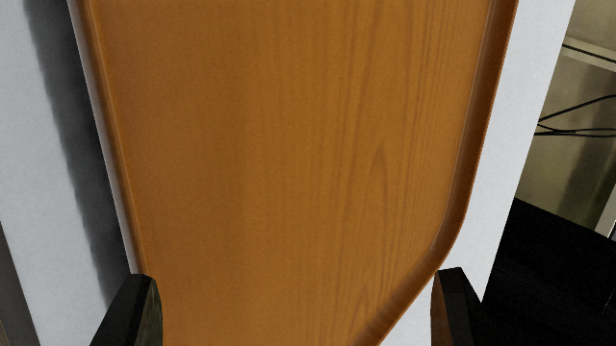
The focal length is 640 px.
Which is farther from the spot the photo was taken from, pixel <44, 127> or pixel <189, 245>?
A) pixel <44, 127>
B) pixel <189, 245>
B)

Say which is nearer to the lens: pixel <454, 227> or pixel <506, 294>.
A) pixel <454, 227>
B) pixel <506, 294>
A)

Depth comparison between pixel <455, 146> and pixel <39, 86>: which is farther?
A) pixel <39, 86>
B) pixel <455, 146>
B)

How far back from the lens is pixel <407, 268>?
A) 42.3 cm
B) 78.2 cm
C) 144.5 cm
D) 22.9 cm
A)

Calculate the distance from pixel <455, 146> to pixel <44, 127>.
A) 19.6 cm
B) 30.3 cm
B)

